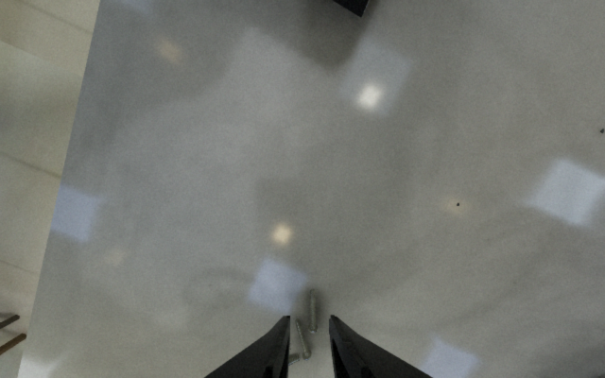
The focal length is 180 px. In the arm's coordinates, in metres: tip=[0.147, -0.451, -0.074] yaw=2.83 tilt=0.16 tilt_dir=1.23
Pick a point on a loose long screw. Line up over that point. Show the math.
Loose long screw: at (313, 327)
Spot straight below the gripper: (308, 302)
Offset right in the image ≈ 0.003 m
Offset up in the image ≈ -0.017 m
Image right, in the arm's axes = (cos(yaw), sin(yaw)) = (cos(2.83), sin(2.83)) = (-0.952, 0.307)
Image up, in the arm's axes = (-sin(yaw), cos(yaw)) = (-0.307, -0.952)
Move = offset right × image right + offset up × image up = 0.003 × (-0.952, 0.307) + (-0.017) × (-0.307, -0.952) = (0.002, 0.017) m
Goal = tip + move = (0.147, -0.451) + (0.002, 0.017) = (0.149, -0.434) m
Distance to move = √(0.002² + 0.017²) = 0.017 m
Lined up before moving (within 0.02 m)? 0.017 < 0.02, so yes
